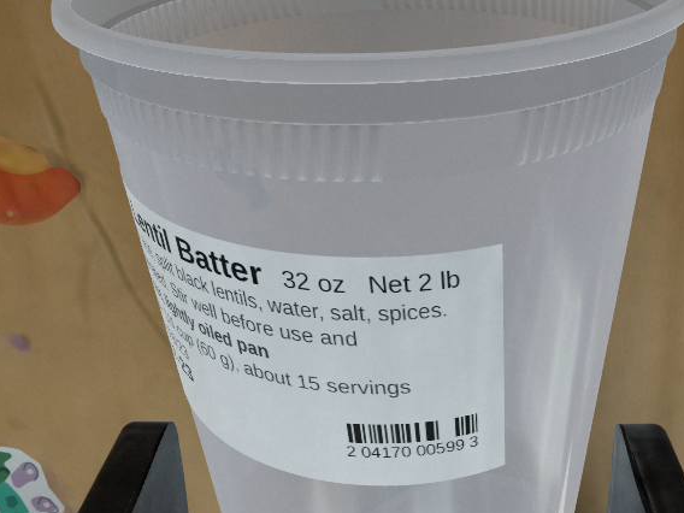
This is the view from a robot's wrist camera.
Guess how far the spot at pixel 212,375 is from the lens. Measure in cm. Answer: The depth is 16.9 centimetres.
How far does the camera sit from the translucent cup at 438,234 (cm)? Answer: 13.6 centimetres, roughly.
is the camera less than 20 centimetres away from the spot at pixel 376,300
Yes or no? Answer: Yes.
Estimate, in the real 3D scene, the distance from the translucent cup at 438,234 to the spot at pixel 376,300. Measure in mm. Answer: That's roughly 15 millimetres.
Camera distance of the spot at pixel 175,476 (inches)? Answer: About 5.2 inches.
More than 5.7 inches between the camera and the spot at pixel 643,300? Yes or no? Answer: Yes.
